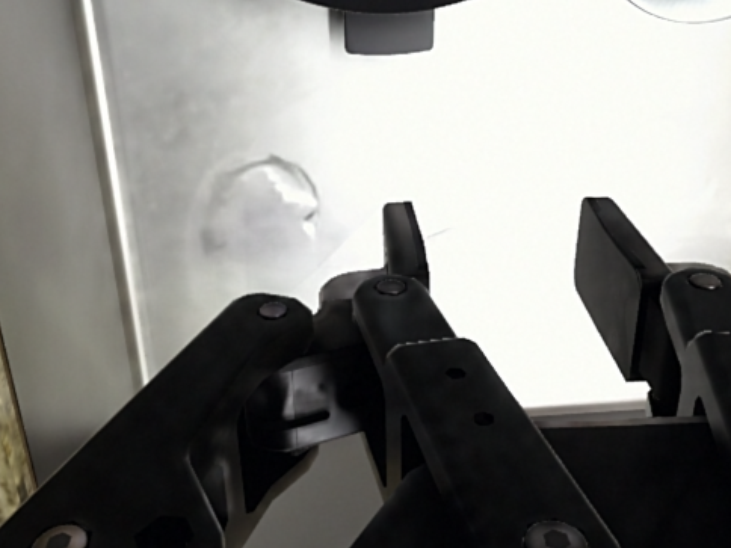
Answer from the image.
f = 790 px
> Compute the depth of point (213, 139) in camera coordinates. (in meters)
Roughly 0.357 m from the viewpoint.
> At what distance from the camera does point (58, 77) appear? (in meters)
Depth: 0.299 m.
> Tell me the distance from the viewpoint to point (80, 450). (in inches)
Looks like 3.6 in.
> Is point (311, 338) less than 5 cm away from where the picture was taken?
No
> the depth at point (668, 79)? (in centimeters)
The depth is 36.4 cm.
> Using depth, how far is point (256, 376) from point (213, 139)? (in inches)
They're about 10.5 in apart.
